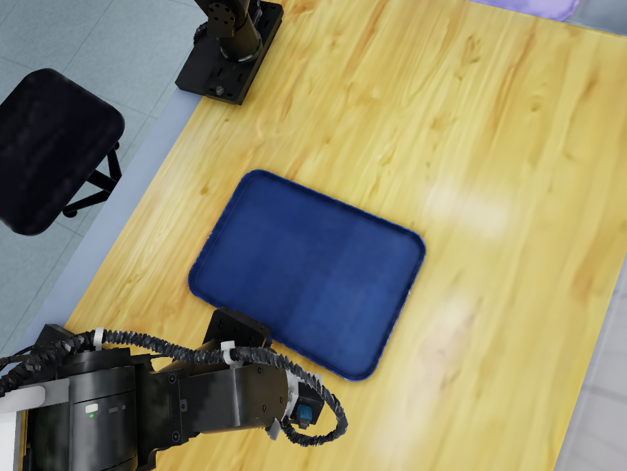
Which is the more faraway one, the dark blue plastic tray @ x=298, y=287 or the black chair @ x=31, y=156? The black chair.
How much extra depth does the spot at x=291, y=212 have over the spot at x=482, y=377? Approximately 4 inches.
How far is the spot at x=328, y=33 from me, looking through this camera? Approximately 24 inches.
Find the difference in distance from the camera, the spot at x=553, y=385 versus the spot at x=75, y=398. Approximately 7 inches.
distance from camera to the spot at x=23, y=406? Approximately 8 inches.
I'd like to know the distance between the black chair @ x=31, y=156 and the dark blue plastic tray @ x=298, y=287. Approximately 39 inches.
